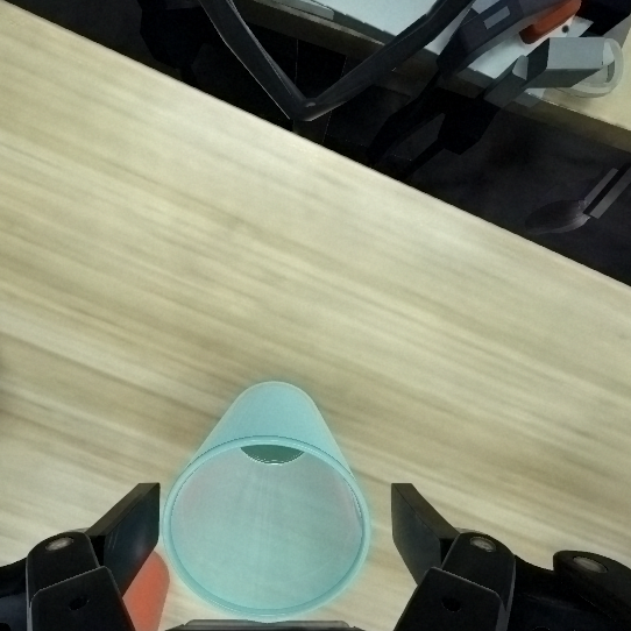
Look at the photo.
Query: Measured side to side, is the light cyan cup at (292, 516) larger than 0.04 m?
A. No
B. Yes
Result: B. Yes
